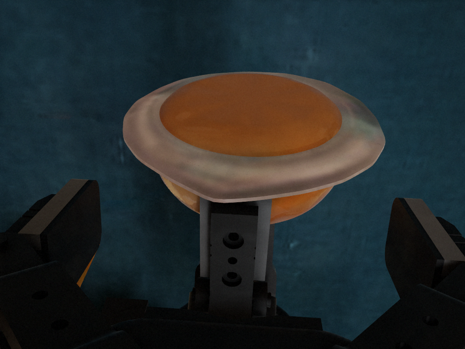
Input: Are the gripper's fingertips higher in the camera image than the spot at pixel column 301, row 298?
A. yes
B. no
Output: A
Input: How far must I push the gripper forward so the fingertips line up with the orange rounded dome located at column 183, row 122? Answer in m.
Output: 0.018 metres.
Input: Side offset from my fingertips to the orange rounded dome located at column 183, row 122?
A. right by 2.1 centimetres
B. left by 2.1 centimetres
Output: B
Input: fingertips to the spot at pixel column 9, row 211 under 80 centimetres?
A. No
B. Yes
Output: B
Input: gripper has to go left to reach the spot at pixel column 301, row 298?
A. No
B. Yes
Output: A
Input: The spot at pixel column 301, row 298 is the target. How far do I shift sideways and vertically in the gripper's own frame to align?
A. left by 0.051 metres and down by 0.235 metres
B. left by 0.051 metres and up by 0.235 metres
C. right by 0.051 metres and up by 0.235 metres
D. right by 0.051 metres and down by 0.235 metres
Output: D
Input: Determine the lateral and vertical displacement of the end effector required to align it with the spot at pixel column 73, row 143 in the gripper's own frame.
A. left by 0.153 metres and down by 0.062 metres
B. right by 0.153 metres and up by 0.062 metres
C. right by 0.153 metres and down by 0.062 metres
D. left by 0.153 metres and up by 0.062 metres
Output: A
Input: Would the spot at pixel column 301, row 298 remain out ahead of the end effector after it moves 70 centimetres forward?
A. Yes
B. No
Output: B
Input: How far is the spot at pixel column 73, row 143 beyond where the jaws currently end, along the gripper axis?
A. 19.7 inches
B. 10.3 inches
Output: B
